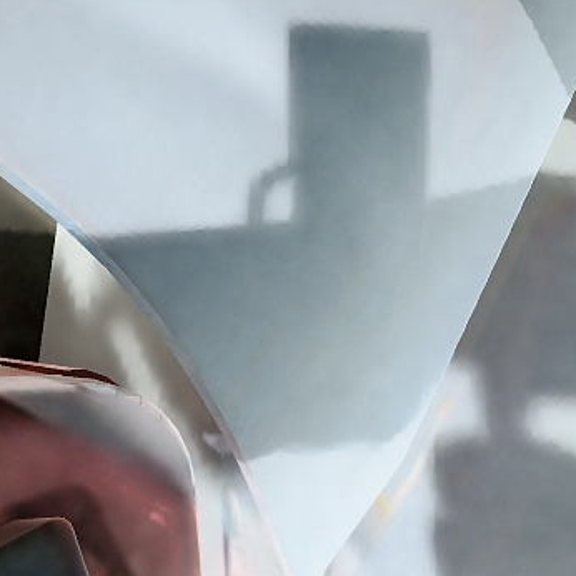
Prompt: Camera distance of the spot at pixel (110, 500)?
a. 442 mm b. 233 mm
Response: a.

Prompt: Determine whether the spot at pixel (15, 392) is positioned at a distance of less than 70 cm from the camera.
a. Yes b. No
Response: a.

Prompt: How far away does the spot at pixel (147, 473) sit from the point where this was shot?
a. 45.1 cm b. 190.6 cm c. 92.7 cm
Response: a.

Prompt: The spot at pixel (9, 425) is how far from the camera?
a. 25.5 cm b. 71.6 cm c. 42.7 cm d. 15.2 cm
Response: c.

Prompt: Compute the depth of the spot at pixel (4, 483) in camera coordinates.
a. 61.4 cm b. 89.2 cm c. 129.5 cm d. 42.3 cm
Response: d.

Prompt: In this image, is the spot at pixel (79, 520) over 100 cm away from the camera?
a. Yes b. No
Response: b.

